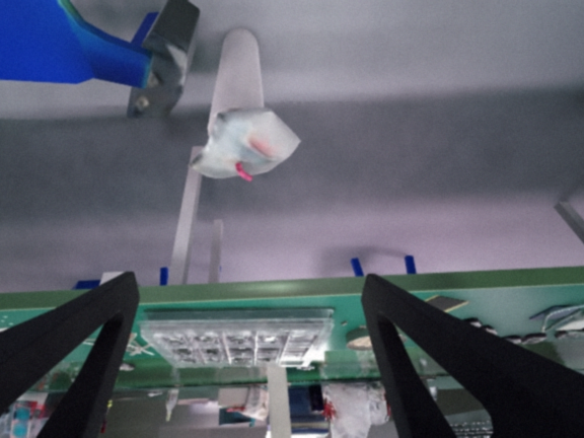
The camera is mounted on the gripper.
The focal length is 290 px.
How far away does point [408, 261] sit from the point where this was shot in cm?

188 centimeters.

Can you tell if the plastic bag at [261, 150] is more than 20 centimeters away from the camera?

Yes.

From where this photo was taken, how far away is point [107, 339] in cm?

9 centimeters.

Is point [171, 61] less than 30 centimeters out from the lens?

No.

